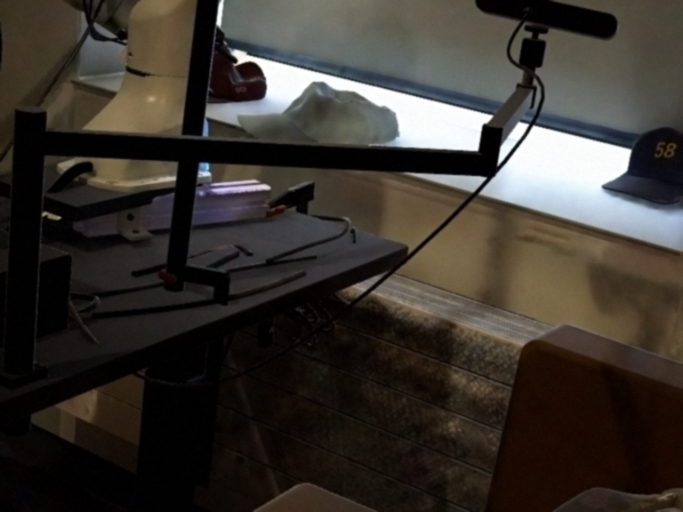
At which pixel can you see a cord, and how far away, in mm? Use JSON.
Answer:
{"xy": [321, 217], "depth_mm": 1962}

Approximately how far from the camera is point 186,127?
1.522 meters

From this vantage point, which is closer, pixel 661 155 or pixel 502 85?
pixel 661 155

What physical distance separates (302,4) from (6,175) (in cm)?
109.0

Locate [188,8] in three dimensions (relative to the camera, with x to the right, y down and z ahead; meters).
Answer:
(-0.203, -0.330, 1.758)

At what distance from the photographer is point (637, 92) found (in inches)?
90.75

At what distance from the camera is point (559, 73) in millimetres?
2383

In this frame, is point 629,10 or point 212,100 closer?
point 629,10

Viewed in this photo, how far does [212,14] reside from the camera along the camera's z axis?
147.9 centimetres

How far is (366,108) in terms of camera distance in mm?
2261

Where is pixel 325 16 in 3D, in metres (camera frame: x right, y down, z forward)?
(-0.033, -0.483, 2.659)

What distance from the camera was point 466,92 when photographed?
250.0 cm

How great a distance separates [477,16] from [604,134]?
335 millimetres

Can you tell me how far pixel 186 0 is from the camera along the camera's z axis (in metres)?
1.752

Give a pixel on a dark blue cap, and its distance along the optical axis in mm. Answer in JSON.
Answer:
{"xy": [654, 181], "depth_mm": 2189}

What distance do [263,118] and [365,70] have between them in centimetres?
40.6

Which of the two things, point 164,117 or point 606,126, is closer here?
point 164,117

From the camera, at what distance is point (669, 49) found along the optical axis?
88.86 inches

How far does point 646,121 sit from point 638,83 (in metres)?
0.068
